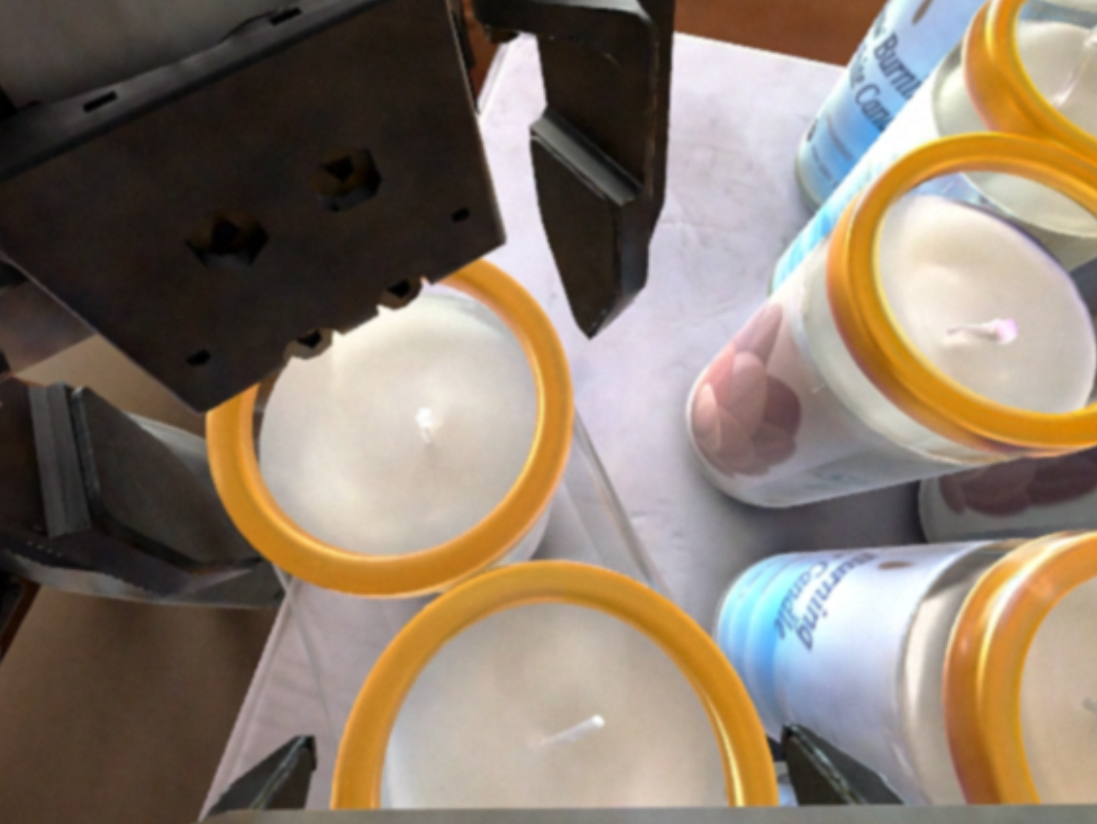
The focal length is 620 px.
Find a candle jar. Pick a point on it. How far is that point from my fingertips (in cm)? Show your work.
Where the fingertips would meet: at (545, 731), depth: about 11.6 cm
Candle jar: at (1066, 321), depth: about 14.7 cm
Ahead = object depth - fingertip depth = 14.7 - 11.6 = 3.1 cm
Right of the fingertips: about 12.4 cm
Down from the fingertips: about -7.8 cm
Distance = sqrt(ahead^2 + right^2 + down^2) = sqrt(3.1^2 + 12.4^2 + (-7.8)^2) = 15.0 cm
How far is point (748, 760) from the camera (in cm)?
9.6
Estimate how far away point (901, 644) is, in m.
0.125
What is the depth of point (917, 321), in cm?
14.9
